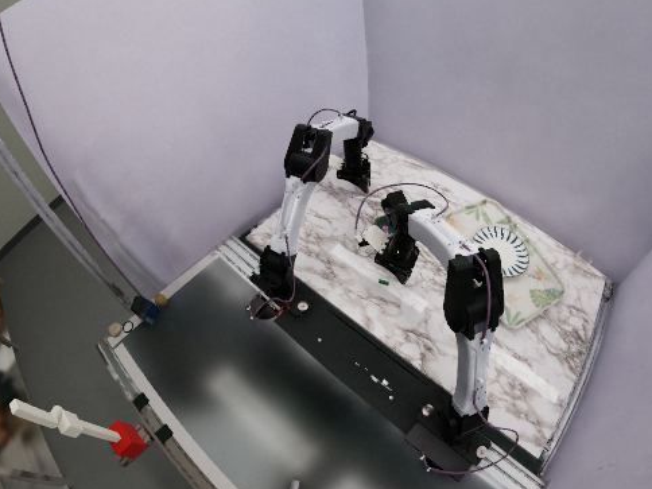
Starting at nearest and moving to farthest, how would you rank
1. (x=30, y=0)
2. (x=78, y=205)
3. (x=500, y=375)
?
(x=30, y=0) < (x=78, y=205) < (x=500, y=375)

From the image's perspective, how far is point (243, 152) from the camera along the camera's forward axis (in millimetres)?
980

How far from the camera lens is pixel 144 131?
713mm

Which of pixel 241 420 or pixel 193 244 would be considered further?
pixel 193 244

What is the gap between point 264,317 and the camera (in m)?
0.920

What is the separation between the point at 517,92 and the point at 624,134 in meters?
0.350

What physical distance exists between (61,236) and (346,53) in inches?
42.09

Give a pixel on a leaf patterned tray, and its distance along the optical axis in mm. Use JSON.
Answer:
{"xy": [536, 299], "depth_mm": 885}

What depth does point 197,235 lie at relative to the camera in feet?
3.242

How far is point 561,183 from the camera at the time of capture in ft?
2.983

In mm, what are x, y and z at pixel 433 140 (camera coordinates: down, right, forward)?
(-397, 413, 1202)

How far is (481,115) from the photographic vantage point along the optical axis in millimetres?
988

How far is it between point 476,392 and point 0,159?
1.053m

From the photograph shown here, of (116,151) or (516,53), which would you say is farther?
(516,53)

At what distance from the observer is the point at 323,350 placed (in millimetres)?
837

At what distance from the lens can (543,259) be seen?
0.965m

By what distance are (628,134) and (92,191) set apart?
4.705ft

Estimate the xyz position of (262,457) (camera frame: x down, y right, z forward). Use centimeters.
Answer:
(50.1, -14.2, 66.7)
